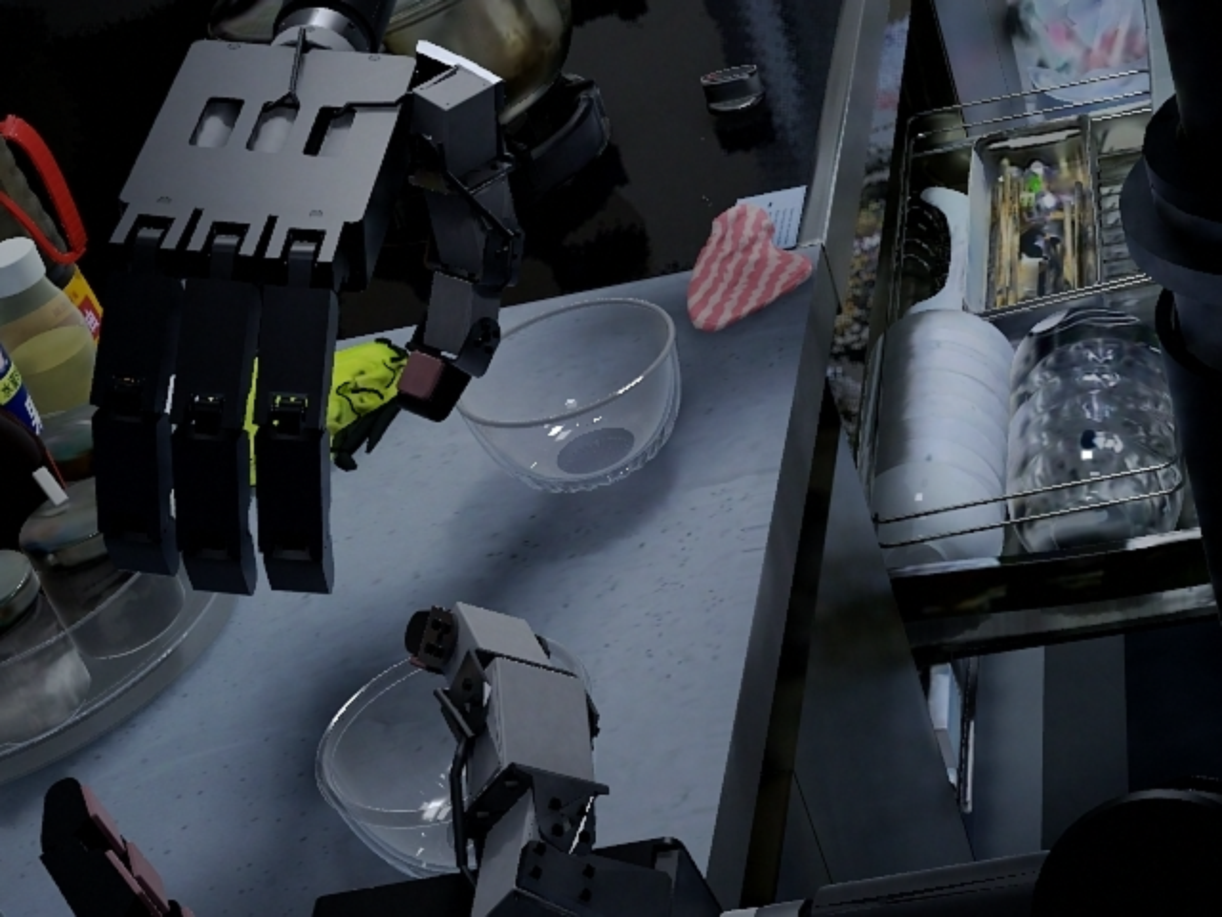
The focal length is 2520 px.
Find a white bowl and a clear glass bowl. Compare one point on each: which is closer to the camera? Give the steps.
White bowl: pixel (990, 482), depth ~ 191.2 cm
Clear glass bowl: pixel (575, 392), depth ~ 146.9 cm
Compare the depths: 146.9 < 191.2
Answer: clear glass bowl
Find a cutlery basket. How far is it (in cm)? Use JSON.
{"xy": [1033, 148], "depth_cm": 236.4}
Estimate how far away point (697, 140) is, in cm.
178.2
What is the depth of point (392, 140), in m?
1.12
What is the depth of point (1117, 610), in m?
1.85
